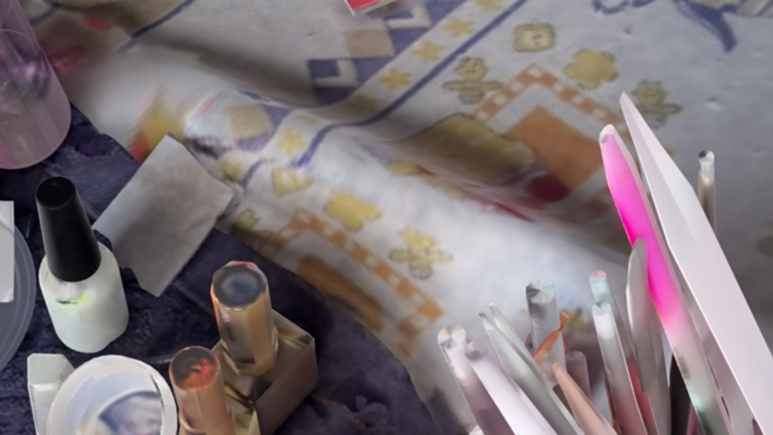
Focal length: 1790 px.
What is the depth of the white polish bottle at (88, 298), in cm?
62.0
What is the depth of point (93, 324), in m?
0.626
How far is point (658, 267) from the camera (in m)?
0.480
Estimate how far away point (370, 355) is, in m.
0.641
